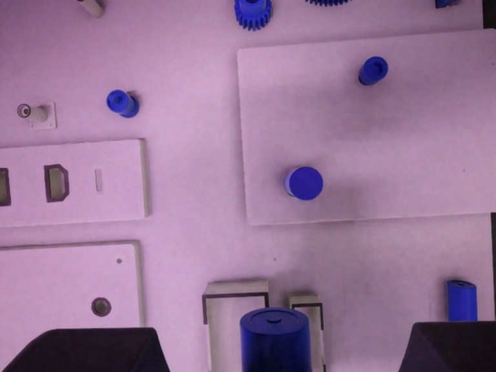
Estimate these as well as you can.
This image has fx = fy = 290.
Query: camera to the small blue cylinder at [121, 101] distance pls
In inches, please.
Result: Around 7 inches
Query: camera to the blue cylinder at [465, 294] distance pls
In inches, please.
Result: Around 7 inches
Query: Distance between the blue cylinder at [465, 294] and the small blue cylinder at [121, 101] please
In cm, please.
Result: Around 23 centimetres
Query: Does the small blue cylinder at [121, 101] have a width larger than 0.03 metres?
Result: No
